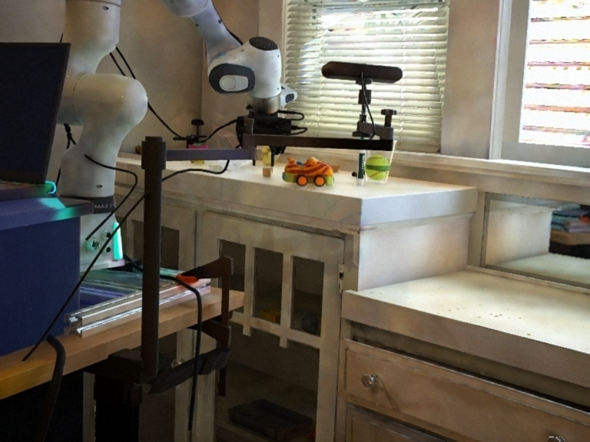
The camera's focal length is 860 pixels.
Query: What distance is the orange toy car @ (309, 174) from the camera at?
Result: 2.08 metres
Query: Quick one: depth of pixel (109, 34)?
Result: 1.74 metres
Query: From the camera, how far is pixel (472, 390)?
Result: 1.71 metres
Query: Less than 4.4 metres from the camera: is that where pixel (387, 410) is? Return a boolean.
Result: true
